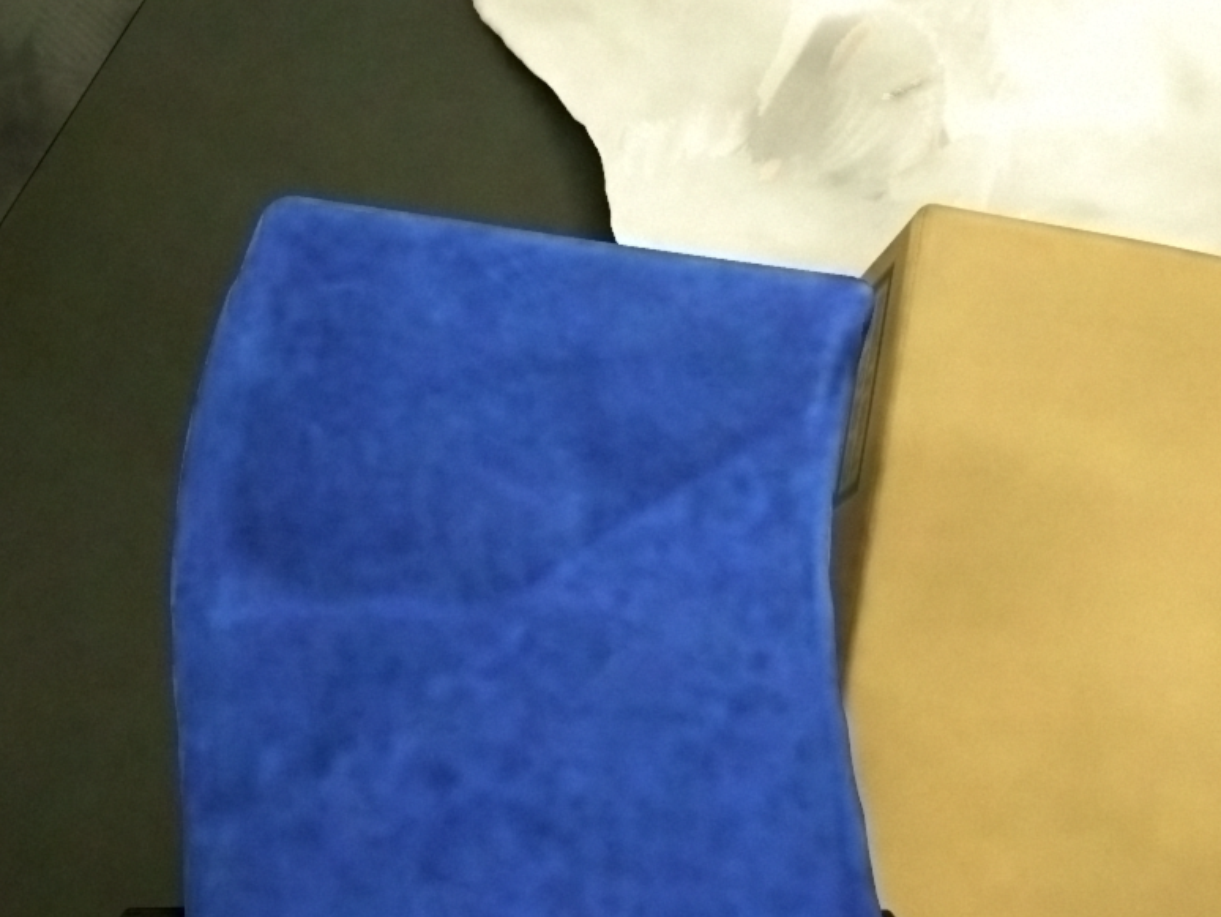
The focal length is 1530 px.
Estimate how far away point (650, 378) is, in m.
0.156
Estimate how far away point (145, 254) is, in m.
0.501
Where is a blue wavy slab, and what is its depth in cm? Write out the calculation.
Location: (518, 744)
Endpoints: (172, 661), (837, 670)
Span in pixels = sqrt((837 - 172)**2 + (670 - 661)**2) = 665 px
Physical span ~ 6.4 cm
Distance = focal length * physical span / span in pixels = 1530 * 6.4 / 665 = 14.7 cm
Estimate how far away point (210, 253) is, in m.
0.502
